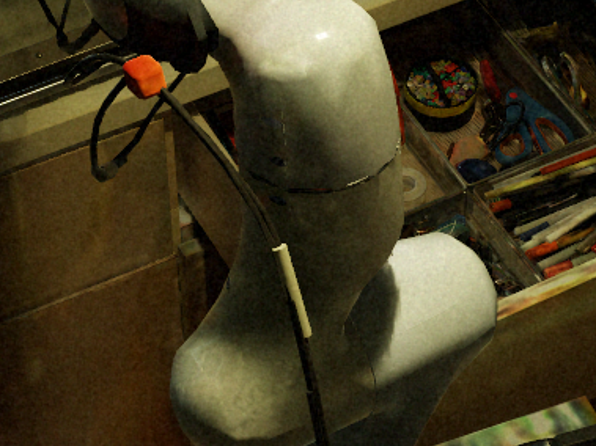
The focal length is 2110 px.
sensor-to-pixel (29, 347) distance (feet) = 7
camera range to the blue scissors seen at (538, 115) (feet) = 7
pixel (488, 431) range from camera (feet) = 6
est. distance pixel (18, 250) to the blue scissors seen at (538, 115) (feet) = 2
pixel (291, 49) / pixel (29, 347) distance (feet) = 3
